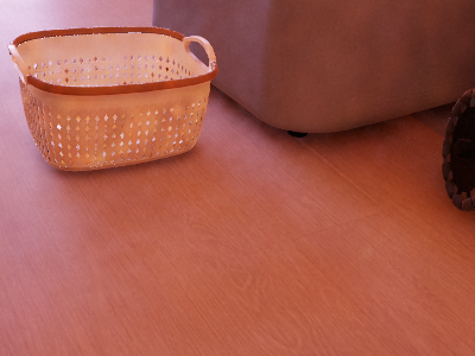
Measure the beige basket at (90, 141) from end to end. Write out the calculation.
Physical size ≈ 27.5 cm
Opposite edges: (22, 103), (210, 88)
Apparent size = √((210 − 22)² + (103 − 88)²) = 189 px
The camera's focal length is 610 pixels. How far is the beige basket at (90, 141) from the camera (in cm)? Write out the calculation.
Distance from the camera = focal length × physical size ÷ apparent size = 610 × 27.5 ÷ 189 = 88.8 cm
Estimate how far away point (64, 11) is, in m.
1.52
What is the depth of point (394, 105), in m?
1.14
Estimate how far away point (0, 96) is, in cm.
108.3
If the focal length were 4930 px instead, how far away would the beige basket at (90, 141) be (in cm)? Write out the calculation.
Distance from the camera = focal length × physical size ÷ apparent size = 4930 × 27.5 ÷ 189 = 717.3 cm
